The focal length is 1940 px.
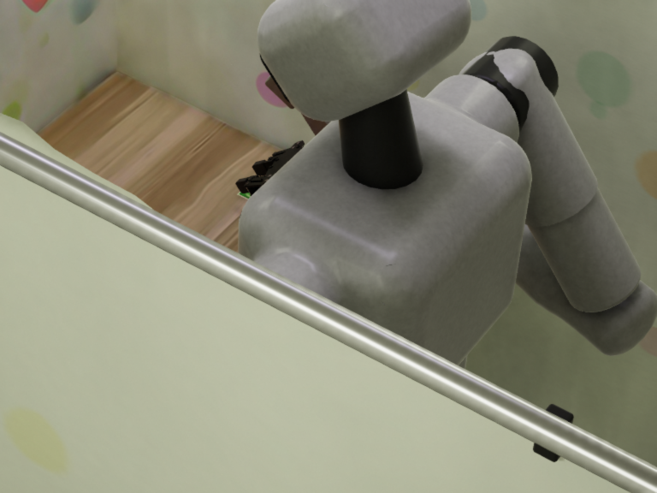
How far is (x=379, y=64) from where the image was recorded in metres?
1.615

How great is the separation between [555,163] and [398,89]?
37.8cm

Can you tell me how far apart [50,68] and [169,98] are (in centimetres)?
18.4

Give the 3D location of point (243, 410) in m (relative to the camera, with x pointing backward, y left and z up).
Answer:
(-1.110, 0.049, -0.094)

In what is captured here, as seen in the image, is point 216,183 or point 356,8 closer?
point 356,8

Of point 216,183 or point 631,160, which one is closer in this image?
point 631,160

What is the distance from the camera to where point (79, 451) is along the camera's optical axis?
4.155 ft

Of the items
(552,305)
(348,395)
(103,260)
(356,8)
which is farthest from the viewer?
(552,305)

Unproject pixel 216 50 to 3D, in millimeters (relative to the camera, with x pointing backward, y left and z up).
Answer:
(-2519, 146, 255)

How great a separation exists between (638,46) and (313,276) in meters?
0.601

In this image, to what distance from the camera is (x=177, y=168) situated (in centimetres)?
252.2

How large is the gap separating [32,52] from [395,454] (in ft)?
4.953

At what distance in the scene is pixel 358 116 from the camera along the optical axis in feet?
5.640

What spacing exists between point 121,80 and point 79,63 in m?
0.087

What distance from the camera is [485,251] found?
5.872 ft

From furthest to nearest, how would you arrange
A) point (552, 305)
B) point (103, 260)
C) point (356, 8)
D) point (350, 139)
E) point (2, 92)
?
point (2, 92) → point (552, 305) → point (350, 139) → point (356, 8) → point (103, 260)

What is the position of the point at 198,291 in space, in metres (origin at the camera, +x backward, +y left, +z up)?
(-1.076, 0.072, -0.025)

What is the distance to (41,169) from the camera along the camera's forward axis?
101.3 centimetres

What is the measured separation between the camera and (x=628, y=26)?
2.117 metres

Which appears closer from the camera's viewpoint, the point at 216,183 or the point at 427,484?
the point at 427,484

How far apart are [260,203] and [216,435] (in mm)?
617

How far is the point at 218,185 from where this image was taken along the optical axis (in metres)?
2.501

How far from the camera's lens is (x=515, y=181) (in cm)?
180.3
